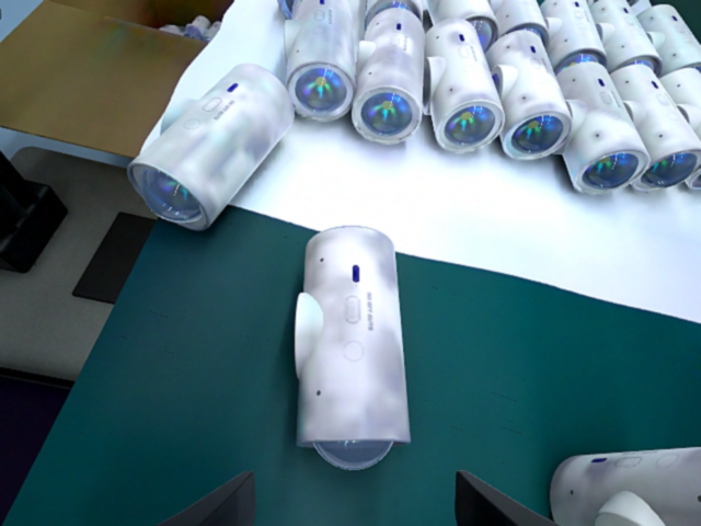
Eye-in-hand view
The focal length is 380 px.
What lateral offset do the fingertips have to make up to be aligned with pixel (607,202), in cm? Answer: right: 19.9 cm
What's the left-right separation from the fingertips to pixel (106,432), in cm? Answer: left: 10.8 cm
Gripper needs to face the white cylinder at (353,319). What's the shift across and up/down, in cm? Answer: left: 0.0 cm, up: 3.5 cm
Distance from the jaw tips to the white cylinder at (353,319) along the approach axis, in cm? Answer: 5.7 cm
Along the approach direction, how far must the gripper still advance to reach pixel (106,432), in cm? Answer: 5.6 cm
